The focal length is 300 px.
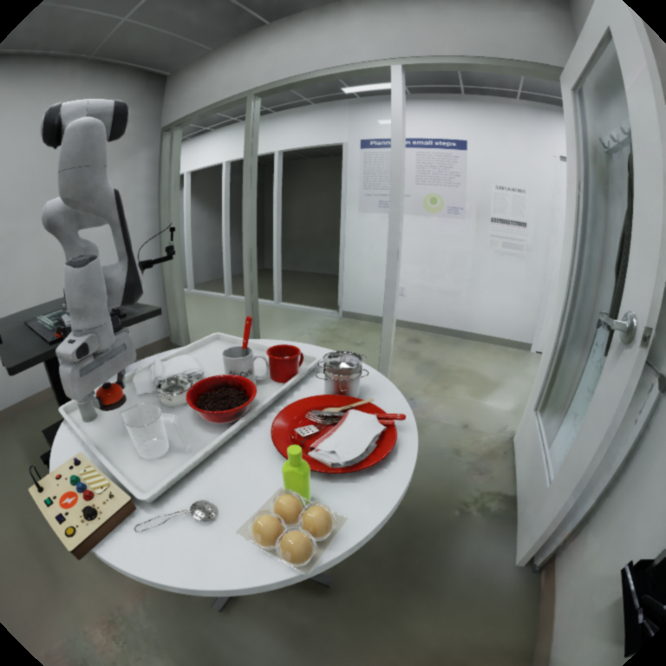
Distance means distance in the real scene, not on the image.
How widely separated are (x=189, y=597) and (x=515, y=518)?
4.624 feet

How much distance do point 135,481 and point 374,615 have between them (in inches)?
35.62

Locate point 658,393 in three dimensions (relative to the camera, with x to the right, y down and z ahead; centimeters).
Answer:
(86.2, 16.0, 45.8)

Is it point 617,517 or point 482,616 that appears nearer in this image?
point 617,517

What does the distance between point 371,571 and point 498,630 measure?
0.553 meters

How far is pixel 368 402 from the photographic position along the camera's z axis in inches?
27.20

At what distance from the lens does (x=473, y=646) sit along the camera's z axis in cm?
53.7

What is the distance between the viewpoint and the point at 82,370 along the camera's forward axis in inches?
16.92

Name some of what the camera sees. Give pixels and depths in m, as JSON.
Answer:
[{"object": "red trimmed white cloth", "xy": [337, 451], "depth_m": 0.504}, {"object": "red bowl", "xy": [245, 385], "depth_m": 0.698}, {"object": "orange desk bell", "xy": [116, 396], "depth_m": 0.507}, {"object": "wooden busy board", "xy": [62, 493], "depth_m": 0.323}]

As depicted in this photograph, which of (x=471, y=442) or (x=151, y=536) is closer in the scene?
(x=151, y=536)

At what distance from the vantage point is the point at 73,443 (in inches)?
18.71

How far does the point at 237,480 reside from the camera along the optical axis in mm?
475

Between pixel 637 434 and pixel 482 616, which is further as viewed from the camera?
pixel 482 616

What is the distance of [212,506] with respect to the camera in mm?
405

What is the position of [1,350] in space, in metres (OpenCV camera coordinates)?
(-1.059, 0.057, 0.550)

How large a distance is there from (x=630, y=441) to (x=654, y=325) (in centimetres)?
35.3

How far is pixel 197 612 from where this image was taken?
65.7 cm

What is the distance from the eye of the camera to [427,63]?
114.0 centimetres
